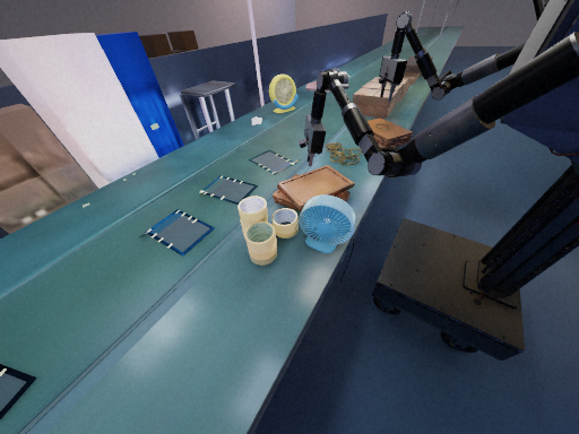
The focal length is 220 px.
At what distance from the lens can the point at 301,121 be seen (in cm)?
149.4

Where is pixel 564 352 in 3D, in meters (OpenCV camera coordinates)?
(1.380, 0.677, 1.085)

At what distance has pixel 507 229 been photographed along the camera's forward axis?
1.666m

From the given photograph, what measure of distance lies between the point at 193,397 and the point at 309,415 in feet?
2.616

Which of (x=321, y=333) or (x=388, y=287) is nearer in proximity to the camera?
(x=388, y=287)

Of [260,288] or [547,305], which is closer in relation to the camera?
[260,288]

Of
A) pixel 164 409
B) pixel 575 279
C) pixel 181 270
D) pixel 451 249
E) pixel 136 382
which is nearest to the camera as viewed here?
pixel 164 409

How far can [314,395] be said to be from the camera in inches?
40.09

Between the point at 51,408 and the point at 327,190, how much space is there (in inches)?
34.45

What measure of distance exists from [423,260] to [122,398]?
1.212 m

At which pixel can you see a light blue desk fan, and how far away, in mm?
[318, 224], 635 mm

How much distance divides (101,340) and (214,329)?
278 millimetres

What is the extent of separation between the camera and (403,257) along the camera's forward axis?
110.9cm

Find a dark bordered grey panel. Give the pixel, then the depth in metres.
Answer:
(219, 184), 0.987 metres

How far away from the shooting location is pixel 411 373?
1.057m

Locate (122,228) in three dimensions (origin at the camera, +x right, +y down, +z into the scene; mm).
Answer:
(-627, 45, 814)

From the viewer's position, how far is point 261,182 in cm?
98.5

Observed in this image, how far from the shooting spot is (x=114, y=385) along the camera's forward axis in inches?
18.03

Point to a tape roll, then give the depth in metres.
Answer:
[268, 228], 0.640 metres

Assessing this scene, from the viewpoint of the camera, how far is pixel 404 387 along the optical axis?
1.021 meters
